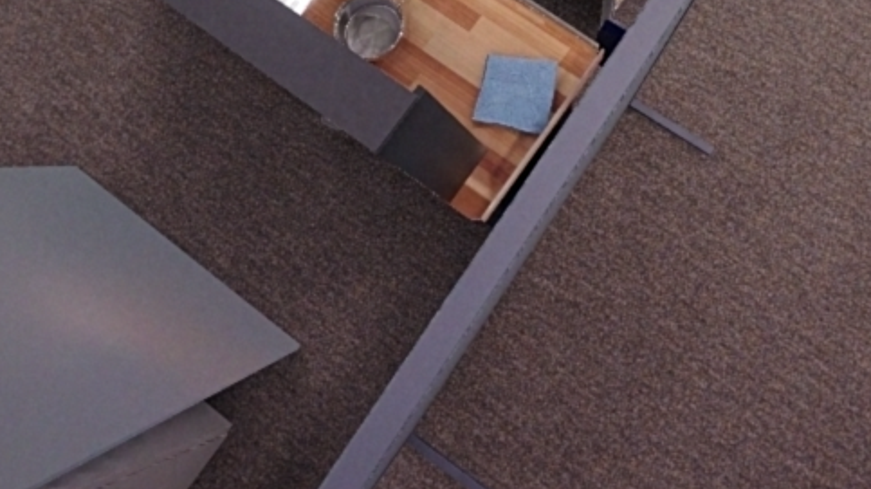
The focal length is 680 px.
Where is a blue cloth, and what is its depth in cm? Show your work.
Pixel: (514, 89)
Edges: (481, 83), (552, 99)
Size in the image = √((552 - 481)² + (99 - 83)²) = 73 px
Physical size ≈ 10.0 cm
Depth = focal length × physical size / size in the image = 680 × 10.0 / 73 = 93.2 cm
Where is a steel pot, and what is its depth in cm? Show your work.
Pixel: (375, 22)
Edges: (333, 22), (403, 22)
Size in the image = 403 - 333 = 70 px
Physical size ≈ 9.7 cm
Depth = focal length × physical size / size in the image = 680 × 9.7 / 70 = 94.2 cm
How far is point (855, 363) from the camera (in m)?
1.34
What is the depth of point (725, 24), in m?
1.50
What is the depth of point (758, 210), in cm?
141.1
